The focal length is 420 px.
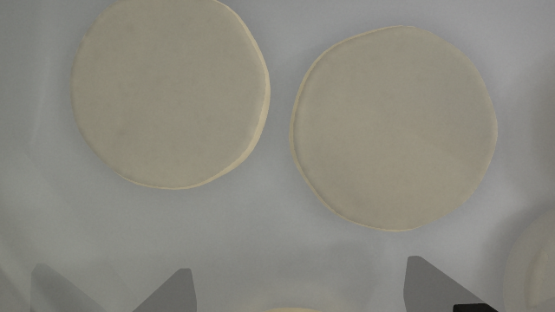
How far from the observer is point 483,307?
3.06 inches

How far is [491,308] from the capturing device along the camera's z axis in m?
0.08

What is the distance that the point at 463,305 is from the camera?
3.09 inches

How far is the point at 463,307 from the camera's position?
3.07 inches
